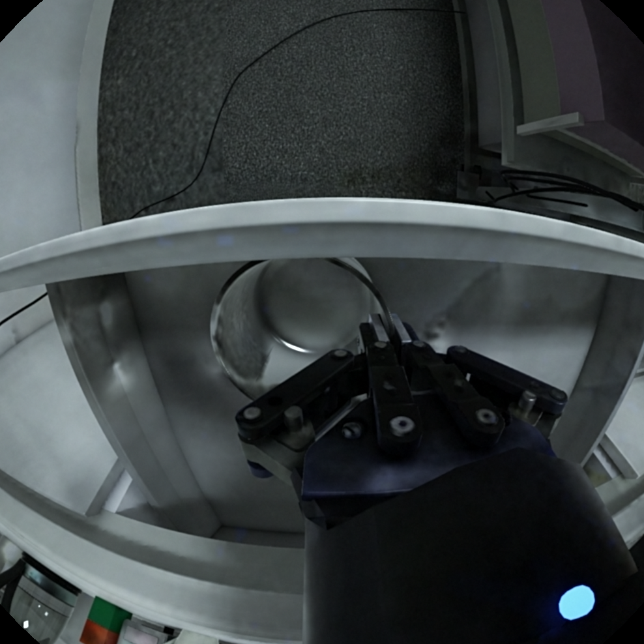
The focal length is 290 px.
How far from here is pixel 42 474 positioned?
0.653ft

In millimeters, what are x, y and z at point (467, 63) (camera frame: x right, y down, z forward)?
(439, -780, 563)

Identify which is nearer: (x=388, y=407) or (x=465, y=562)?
(x=465, y=562)

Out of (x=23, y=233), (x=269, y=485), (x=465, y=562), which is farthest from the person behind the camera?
(x=23, y=233)

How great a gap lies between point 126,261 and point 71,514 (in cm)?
32.1

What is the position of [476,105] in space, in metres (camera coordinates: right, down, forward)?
(0.461, -0.644, 0.624)

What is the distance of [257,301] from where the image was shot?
8.49 inches

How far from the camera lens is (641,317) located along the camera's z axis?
0.171 metres

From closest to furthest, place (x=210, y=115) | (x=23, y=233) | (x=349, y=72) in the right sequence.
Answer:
(x=23, y=233), (x=349, y=72), (x=210, y=115)

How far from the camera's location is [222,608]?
126 mm

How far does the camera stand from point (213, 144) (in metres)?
0.755

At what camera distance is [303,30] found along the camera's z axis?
0.593m

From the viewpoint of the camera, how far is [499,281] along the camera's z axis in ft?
0.711

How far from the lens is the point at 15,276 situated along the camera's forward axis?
7.8 cm

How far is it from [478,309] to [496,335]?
1.42 inches

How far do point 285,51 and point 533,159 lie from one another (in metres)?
0.768

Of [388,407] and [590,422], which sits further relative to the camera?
[590,422]

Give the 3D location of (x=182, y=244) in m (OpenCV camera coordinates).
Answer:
(-0.040, -0.022, 0.076)

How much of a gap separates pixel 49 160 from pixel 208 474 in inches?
39.59

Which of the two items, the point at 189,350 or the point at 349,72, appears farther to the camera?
the point at 349,72

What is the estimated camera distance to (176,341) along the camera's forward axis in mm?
242

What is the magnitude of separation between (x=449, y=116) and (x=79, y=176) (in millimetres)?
1241
